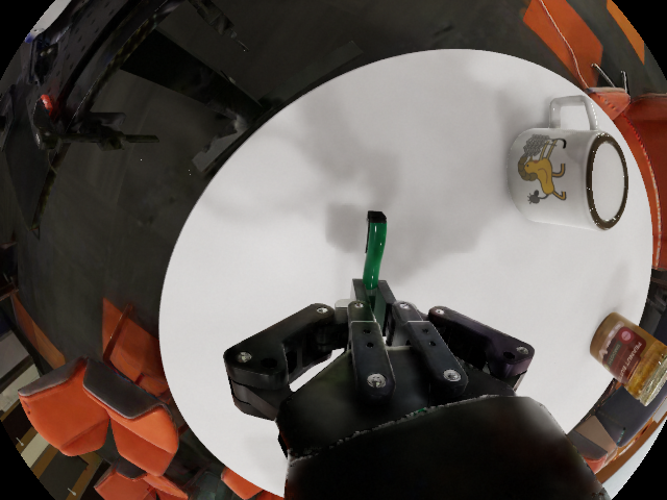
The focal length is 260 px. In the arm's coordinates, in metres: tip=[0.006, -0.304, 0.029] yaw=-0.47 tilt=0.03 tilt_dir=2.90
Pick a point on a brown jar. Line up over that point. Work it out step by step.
Brown jar: at (603, 346)
Going straight down, the gripper lands at: (361, 268)
Gap right in the image ~ 0.399 m
Gap up in the image ~ -0.103 m
Image right, in the arm's axes = (cos(yaw), sin(yaw)) = (cos(-0.47), sin(-0.47)) = (0.892, -0.453)
Image up, in the arm's axes = (-sin(yaw), cos(yaw)) = (0.453, 0.892)
Move = gap right * image right + gap up * image up = 0.399 * (0.892, -0.453) + (-0.103) * (0.453, 0.892) = (0.309, -0.273) m
Goal = tip + move = (0.006, -0.304) + (0.309, -0.273) = (0.315, -0.577) m
Length of the move = sqrt(0.309**2 + (-0.273)**2) = 0.412 m
Lined up to begin with (within 0.02 m)? 0.412 >= 0.02, so no
